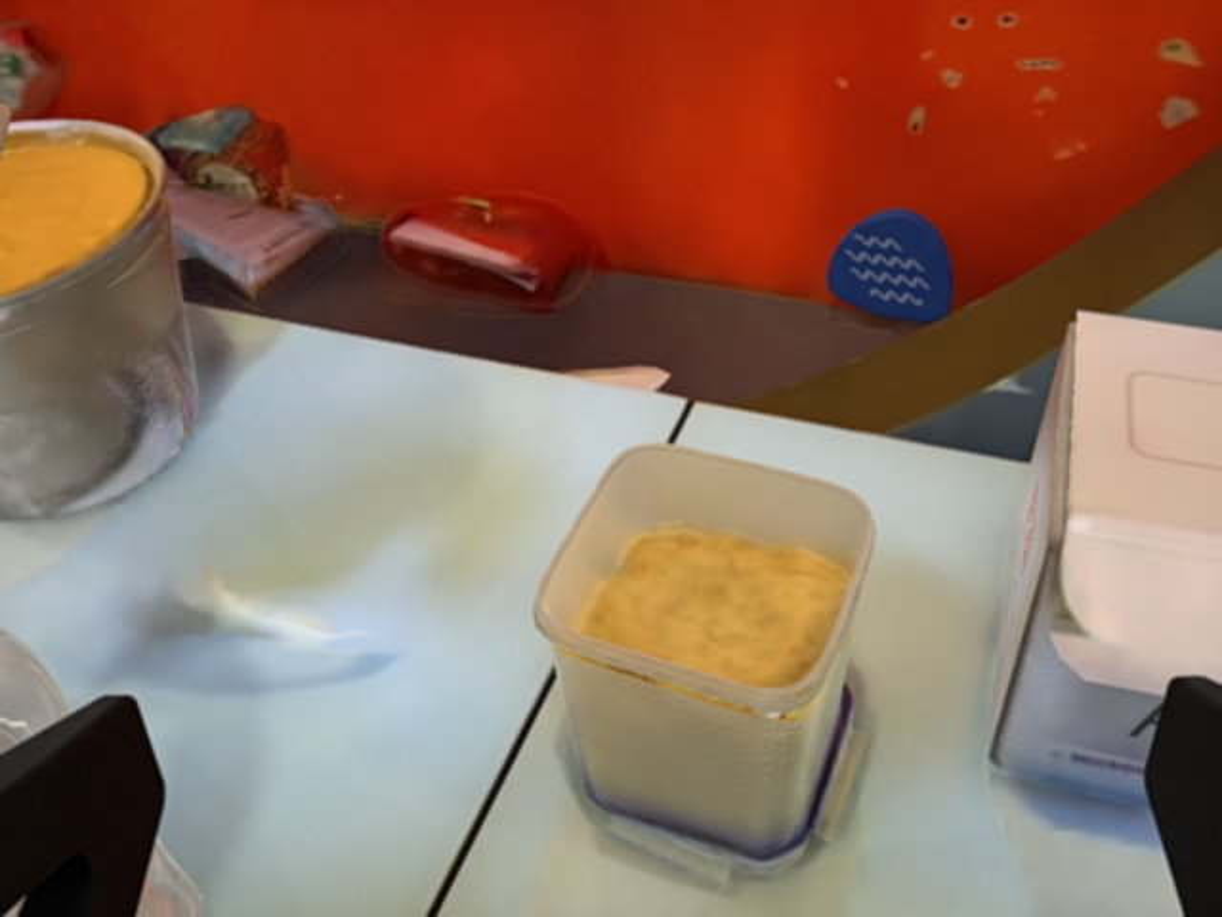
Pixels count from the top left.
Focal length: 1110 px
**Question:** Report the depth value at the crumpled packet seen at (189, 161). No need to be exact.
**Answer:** 1.8 meters

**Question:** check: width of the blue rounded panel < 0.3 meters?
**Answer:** yes

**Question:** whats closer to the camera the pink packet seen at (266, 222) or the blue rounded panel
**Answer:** the blue rounded panel

